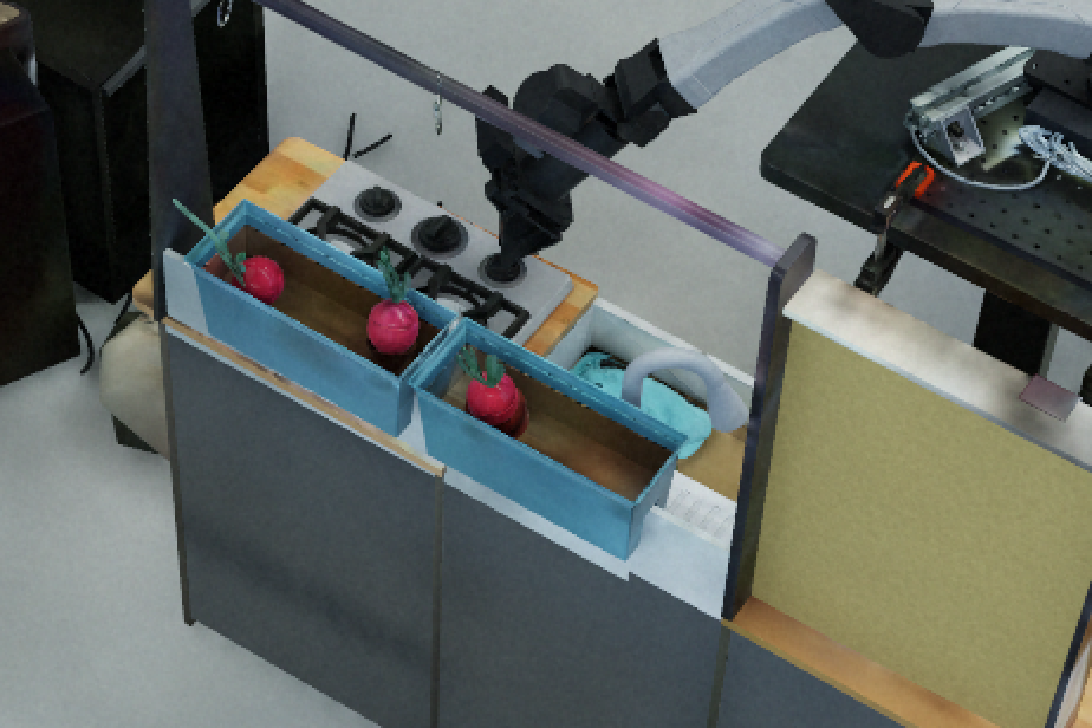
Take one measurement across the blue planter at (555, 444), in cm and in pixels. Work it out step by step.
Real size ≈ 27.2 cm
Edges: (416, 370), (666, 503)
Size in the image = √((666 − 416)² + (503 − 370)²) = 283 px
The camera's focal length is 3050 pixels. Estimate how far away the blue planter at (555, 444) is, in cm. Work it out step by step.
Distance from the camera = focal length × real size ÷ size in the image = 3050 × 27.2 ÷ 283 = 293.1 cm
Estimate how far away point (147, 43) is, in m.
2.870
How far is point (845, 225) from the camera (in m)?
4.104
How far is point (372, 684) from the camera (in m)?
3.443
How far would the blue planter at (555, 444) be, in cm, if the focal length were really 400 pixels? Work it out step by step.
Distance from the camera = focal length × real size ÷ size in the image = 400 × 27.2 ÷ 283 = 38.4 cm
